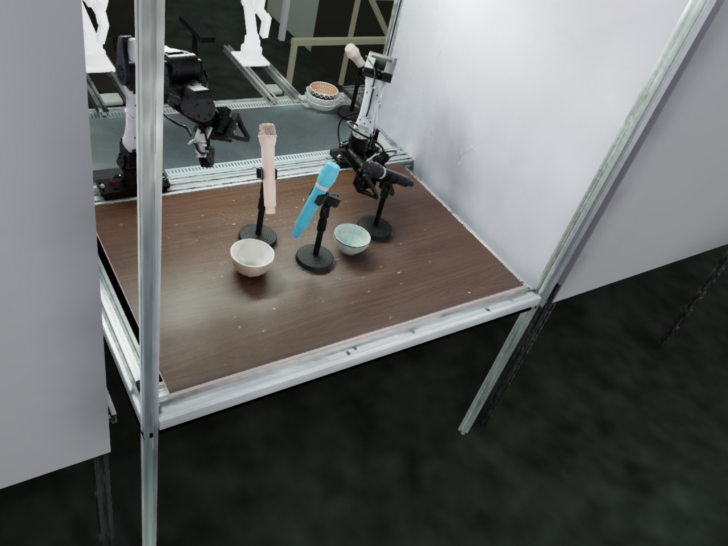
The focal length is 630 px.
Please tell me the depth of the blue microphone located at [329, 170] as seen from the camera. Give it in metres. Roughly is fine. 1.6 meters.
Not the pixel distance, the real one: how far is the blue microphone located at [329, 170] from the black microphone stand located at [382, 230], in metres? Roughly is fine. I'd say 0.4 meters.
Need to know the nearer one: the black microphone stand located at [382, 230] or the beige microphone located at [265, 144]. The beige microphone, I think.
